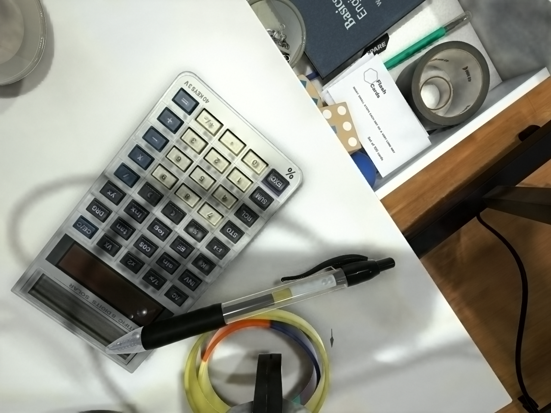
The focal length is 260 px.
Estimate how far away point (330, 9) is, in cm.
32.1
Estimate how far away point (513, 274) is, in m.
0.96
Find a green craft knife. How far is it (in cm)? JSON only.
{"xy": [421, 46], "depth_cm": 34.7}
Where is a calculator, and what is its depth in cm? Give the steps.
Position in the image: (168, 233)
Endpoints: (77, 336), (246, 120)
Apparent size = √((246 - 77)² + (336 - 120)²) = 274 px
Real size ≈ 13.3 cm
Depth = focal length × real size / apparent size = 260 × 13.3 / 274 = 12.6 cm
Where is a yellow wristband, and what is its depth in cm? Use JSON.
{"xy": [285, 315], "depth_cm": 13.3}
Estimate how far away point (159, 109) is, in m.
0.11
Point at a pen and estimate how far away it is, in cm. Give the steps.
Position in the image: (358, 270)
Endpoints: (105, 347), (389, 257)
Apparent size = √((389 - 105)² + (347 - 257)²) = 298 px
Real size ≈ 14.1 cm
Depth = focal length × real size / apparent size = 260 × 14.1 / 298 = 12.3 cm
